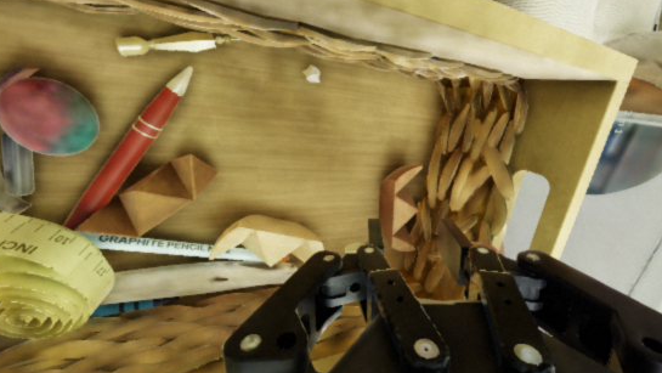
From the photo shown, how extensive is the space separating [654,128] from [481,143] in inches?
15.42

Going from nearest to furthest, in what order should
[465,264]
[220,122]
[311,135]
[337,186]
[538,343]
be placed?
[538,343] → [465,264] → [220,122] → [311,135] → [337,186]

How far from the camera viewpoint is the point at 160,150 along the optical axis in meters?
0.159

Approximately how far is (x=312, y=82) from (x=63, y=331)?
182 mm

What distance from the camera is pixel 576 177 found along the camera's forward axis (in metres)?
0.123

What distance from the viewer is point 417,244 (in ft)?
0.790

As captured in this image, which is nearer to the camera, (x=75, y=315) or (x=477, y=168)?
(x=75, y=315)

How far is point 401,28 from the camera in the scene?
8.3 centimetres

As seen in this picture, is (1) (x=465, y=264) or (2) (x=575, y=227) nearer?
(1) (x=465, y=264)

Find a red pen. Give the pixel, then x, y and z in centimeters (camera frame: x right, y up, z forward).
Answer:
[109, 184], at (-11.1, 0.2, 14.9)

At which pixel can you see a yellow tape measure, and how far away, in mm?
(39, 253), 129 mm

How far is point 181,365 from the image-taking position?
0.510 feet

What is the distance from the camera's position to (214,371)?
15.7cm

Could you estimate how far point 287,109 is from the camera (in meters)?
0.173

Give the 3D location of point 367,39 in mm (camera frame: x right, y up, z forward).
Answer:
(15, 60, 108)

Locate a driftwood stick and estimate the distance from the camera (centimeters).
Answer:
(227, 280), 18.7 centimeters

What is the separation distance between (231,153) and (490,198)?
164 millimetres

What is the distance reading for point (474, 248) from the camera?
0.121 meters

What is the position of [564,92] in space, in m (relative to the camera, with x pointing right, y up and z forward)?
(0.117, 0.047, 0.126)

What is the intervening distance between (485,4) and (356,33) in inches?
1.74
